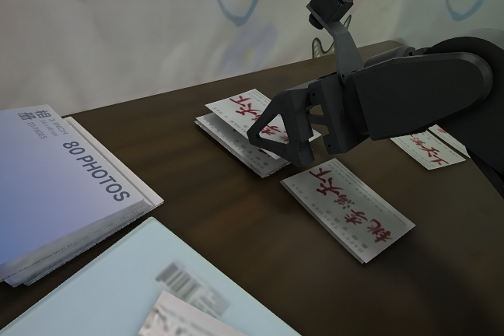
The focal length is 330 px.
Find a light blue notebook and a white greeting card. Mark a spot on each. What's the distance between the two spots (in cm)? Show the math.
Light blue notebook: pixel (96, 304), depth ~ 20.5 cm
White greeting card: pixel (368, 230), depth ~ 31.9 cm
Offset across the image ~ 22.3 cm
Depth offset = 31.9 - 20.5 = 11.4 cm
Total distance = sqrt(offset across the image**2 + depth offset**2) = sqrt(22.3**2 + 11.4**2) = 25.0 cm
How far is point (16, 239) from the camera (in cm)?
20.4
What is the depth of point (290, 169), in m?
0.37
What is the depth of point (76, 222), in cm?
23.0
